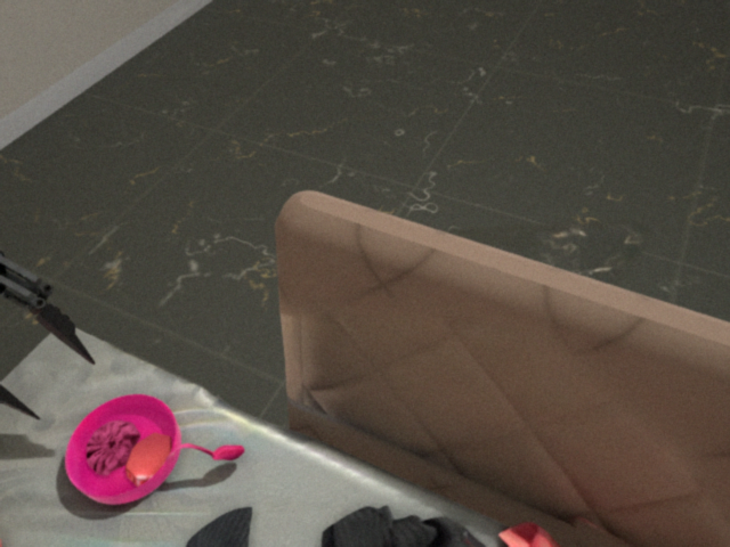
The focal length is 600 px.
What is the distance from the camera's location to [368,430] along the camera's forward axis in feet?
1.943

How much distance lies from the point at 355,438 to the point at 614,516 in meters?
0.248

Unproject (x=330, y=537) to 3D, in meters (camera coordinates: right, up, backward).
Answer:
(-0.028, -0.214, -0.485)

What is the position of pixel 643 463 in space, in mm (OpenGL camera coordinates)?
(208, -141, -445)

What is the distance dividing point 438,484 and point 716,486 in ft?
0.811

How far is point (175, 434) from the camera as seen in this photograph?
1.822 ft

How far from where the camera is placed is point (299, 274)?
512mm

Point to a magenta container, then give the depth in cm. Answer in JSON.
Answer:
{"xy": [157, 415], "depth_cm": 57.0}

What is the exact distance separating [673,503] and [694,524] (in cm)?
2.4

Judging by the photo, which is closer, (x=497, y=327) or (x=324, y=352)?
(x=497, y=327)

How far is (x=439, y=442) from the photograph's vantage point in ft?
1.802

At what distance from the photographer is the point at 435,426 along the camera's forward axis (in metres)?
0.539

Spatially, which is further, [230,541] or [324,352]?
[324,352]

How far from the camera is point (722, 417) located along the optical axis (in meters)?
0.391

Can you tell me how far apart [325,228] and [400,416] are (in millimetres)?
196

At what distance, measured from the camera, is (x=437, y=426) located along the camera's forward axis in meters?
0.538

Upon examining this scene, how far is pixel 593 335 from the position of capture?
40.8 cm

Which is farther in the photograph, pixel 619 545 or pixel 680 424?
pixel 619 545

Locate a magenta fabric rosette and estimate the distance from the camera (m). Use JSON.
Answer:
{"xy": [106, 457], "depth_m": 0.537}
